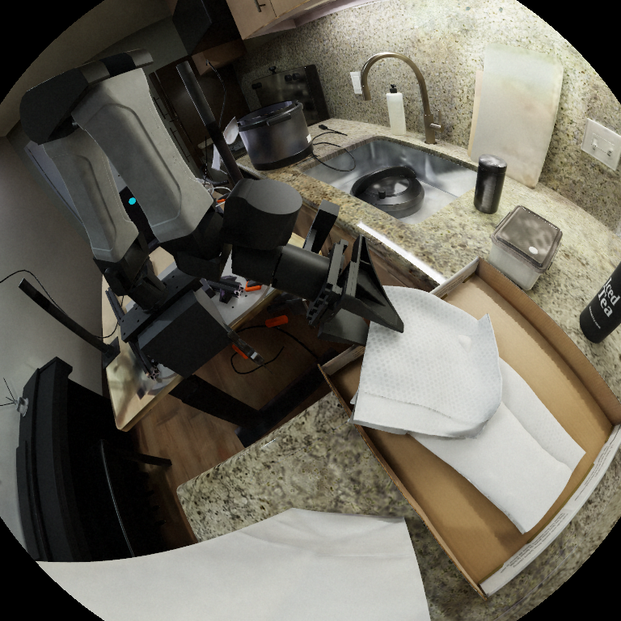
### As seen in the photo, which lies farther from the camera: the spot at pixel [483, 438] or the food container at [525, 253]?
The food container at [525, 253] sits farther back.

### Measure how far the spot at pixel [510, 400] and the food container at [525, 253] are from each other.
~9.3 in

### What's the depth of the cutting board at [508, 112] in this frame?
Depth: 16.0 in.

### Distance from camera to the pressure cooker at [285, 137]: does it exceed 40 in? (yes/no)
no

### How far does the white towel at [397, 366] lie from the point of view of this shot?
Somewhere near 10.4 in.

### What margin of depth does the spot at pixel [510, 400] have over the folded towel at [507, 445]?
1.3 in behind.

### Length of the straight line joining the white towel at [397, 366] and the folded towel at [507, 445]?
Straight line: 7.2 in.

### Which one is farther, camera-wise: the spot at pixel [441, 273] or the spot at pixel [407, 454]?
The spot at pixel [441, 273], by depth.

